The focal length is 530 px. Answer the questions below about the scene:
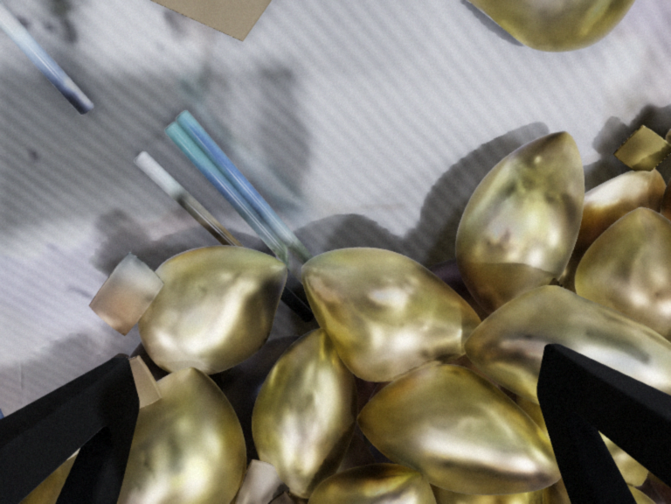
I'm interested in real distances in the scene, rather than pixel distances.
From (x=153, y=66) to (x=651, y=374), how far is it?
0.768 ft

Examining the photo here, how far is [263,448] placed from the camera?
0.231 meters

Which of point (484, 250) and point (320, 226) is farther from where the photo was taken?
point (320, 226)

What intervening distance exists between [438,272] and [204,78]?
14.5cm

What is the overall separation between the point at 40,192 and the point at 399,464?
0.690ft

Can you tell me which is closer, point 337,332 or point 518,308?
point 518,308

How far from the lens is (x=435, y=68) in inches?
9.52

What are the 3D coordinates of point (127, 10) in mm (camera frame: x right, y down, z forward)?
(-88, -101, 221)

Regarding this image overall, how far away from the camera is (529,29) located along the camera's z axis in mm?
215

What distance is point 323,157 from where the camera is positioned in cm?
25.8

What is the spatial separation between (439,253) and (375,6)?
0.426ft

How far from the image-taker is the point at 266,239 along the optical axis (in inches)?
10.58

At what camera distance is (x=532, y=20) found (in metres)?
0.212

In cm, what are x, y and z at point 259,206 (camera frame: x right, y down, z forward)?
(-3.7, -2.3, 26.0)

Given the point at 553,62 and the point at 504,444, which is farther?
the point at 553,62

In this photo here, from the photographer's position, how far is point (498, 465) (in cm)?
19.9

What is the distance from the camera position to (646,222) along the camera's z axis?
214 millimetres
